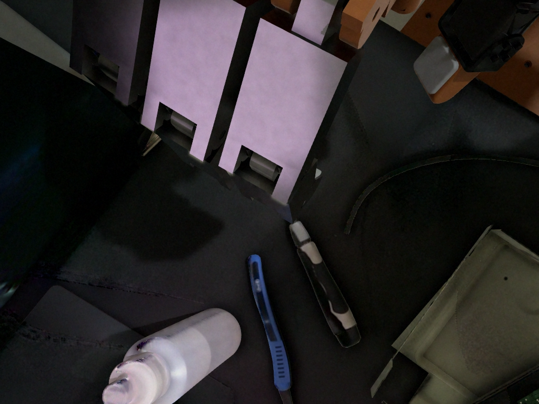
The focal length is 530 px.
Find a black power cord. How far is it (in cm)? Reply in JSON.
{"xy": [368, 189], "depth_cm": 46.2}
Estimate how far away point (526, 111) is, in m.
0.444
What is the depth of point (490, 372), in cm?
43.3
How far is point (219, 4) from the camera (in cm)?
17.2
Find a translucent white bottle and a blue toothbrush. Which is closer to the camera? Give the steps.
Translucent white bottle: at (217, 334), depth: about 42.5 cm
Blue toothbrush: at (256, 277), depth: about 47.3 cm
Compare the depths: 42.5 < 47.3
Answer: translucent white bottle
